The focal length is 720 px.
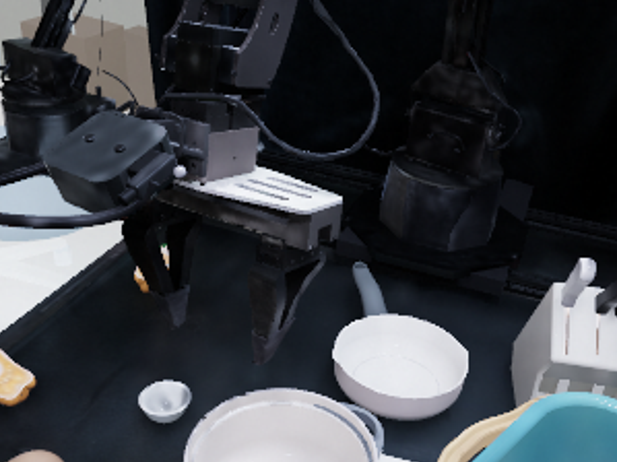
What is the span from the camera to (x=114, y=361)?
630 mm

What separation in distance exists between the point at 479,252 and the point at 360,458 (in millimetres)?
364

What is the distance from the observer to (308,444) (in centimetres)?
49.2

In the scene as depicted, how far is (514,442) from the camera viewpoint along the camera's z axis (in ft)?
1.28

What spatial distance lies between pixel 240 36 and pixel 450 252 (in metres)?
0.43

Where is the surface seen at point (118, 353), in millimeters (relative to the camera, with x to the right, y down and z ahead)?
(-164, 109, 640)

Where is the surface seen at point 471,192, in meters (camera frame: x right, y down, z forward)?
(0.172, -0.039, 0.734)

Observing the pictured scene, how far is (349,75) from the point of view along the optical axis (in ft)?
3.09

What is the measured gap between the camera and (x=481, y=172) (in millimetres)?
752

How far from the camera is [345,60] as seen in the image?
933mm

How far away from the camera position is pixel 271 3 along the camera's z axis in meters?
0.39

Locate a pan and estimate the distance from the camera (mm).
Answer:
(436, 366), 636 mm

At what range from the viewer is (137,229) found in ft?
1.48
